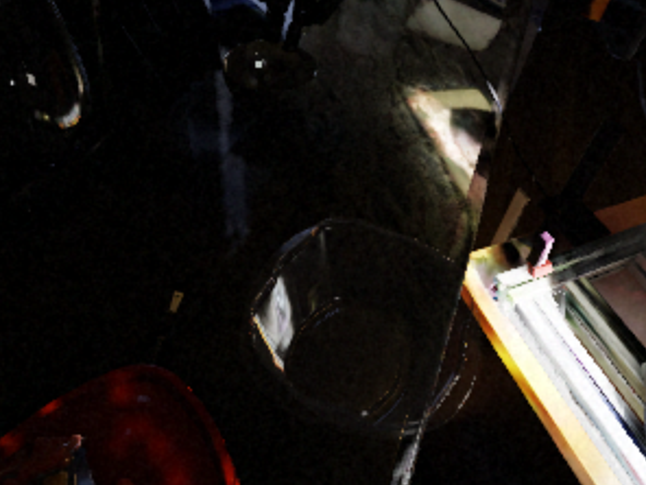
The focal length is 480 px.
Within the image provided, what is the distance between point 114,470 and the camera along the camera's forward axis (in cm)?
38.2

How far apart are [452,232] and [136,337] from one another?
0.328 meters

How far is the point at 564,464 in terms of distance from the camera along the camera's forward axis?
4.270ft

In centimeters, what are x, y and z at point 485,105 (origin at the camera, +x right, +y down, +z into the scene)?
(25.6, -21.7, 68.8)

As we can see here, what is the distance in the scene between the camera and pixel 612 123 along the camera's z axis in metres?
0.586

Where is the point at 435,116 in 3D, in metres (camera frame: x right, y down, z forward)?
(0.169, -0.191, 0.662)

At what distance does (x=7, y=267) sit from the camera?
483mm

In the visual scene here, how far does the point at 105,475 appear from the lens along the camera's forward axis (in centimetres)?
38.1

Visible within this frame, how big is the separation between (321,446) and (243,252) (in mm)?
194

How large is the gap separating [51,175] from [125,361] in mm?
210

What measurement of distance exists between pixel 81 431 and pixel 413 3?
2.825 feet

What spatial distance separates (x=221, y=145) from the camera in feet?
1.959

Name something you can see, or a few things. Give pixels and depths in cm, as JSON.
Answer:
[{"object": "clear container", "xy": [376, 344], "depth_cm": 45.3}]

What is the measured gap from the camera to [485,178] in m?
0.601

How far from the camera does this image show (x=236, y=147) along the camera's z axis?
597mm
